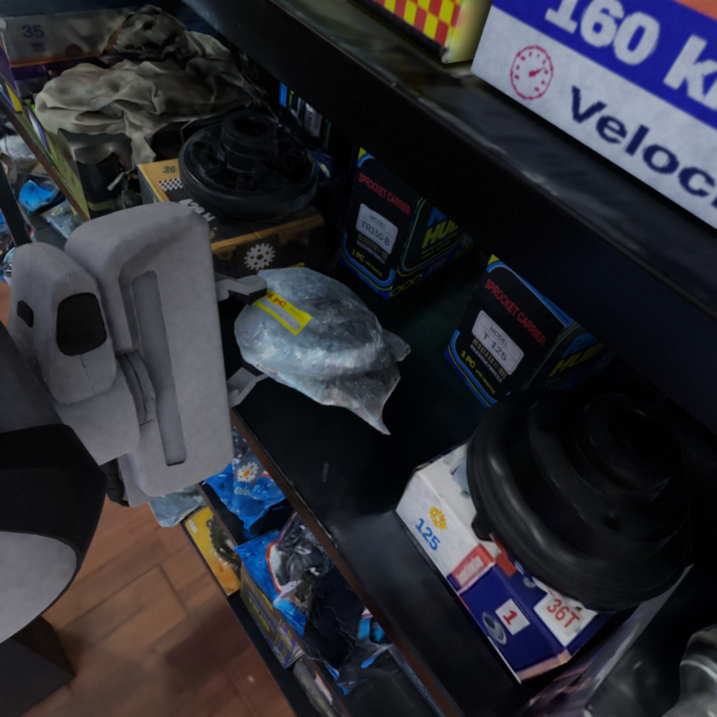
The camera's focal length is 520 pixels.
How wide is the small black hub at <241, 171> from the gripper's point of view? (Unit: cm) about 12.4 cm
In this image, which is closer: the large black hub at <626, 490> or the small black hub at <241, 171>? the large black hub
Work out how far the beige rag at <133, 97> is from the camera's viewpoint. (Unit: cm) about 50.7 cm
